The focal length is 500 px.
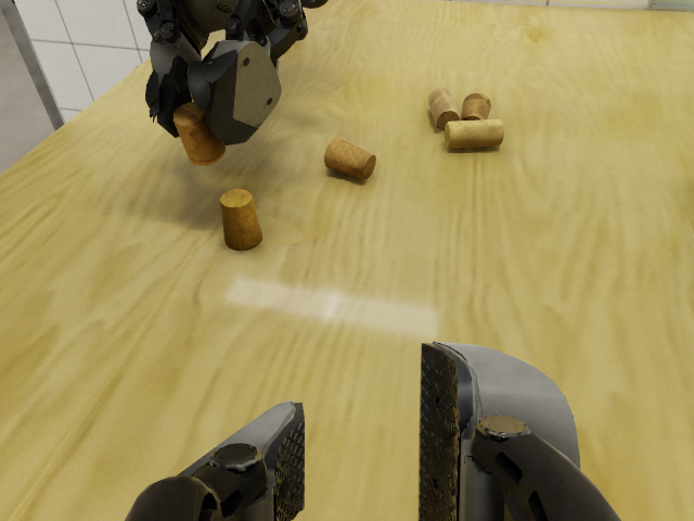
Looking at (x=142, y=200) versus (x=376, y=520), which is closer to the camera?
(x=376, y=520)

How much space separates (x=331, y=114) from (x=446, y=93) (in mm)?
94

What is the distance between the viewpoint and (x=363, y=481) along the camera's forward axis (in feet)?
0.640

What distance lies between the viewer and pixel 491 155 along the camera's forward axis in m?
0.368

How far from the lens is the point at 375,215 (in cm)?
31.8

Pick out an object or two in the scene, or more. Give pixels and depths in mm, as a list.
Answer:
- light cork (442, 102): 390 mm
- brown cork (243, 229): 283 mm

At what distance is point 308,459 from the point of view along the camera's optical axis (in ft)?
0.662

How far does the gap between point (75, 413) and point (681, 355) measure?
27.7 cm

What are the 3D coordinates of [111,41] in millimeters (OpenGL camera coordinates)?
(-376, 348, -802)

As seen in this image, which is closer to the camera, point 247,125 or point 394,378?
point 394,378

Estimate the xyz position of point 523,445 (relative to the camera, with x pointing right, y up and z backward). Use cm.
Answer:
(2.5, -2.6, -7.2)

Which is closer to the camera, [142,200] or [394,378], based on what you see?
[394,378]

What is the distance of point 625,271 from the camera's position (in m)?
0.278

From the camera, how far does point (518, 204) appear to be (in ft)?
1.064

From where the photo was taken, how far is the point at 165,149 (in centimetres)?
37.9

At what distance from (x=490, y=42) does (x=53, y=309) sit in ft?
1.579

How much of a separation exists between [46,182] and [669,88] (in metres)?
0.515

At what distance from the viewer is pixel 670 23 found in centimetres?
57.1
